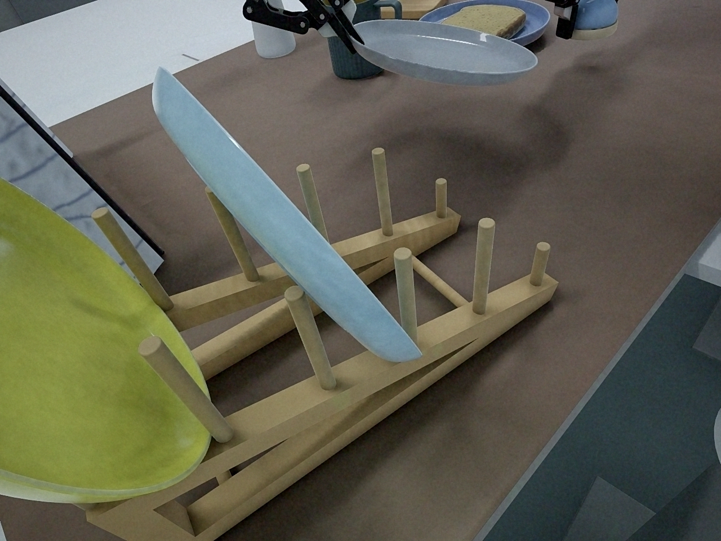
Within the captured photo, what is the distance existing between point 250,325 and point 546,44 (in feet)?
1.976

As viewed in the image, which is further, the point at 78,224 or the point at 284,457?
the point at 78,224

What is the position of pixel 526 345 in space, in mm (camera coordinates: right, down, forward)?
(116, 52, 307)

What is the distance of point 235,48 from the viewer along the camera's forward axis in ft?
2.693

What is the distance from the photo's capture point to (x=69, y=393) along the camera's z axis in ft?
0.561

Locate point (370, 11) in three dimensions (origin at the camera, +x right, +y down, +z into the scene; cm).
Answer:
(1.3, -34.5, 58.8)

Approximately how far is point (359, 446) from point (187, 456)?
4.62 inches

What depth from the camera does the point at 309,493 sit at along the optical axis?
25.9 centimetres

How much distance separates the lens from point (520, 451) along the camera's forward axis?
0.259m

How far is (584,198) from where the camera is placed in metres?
0.404

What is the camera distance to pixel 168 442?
197 mm

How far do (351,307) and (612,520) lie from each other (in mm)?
967

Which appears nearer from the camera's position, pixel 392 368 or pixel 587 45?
pixel 392 368

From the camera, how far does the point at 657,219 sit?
1.224 ft

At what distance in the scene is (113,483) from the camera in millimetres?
152

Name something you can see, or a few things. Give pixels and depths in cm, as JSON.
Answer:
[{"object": "light blue plate", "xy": [218, 166], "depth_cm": 14.6}, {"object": "wooden plate rack", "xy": [372, 386], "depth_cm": 25.1}, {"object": "pale grey plate", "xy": [383, 49], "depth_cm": 44.6}]

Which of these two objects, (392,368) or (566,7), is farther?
(566,7)

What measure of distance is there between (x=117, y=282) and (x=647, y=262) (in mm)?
378
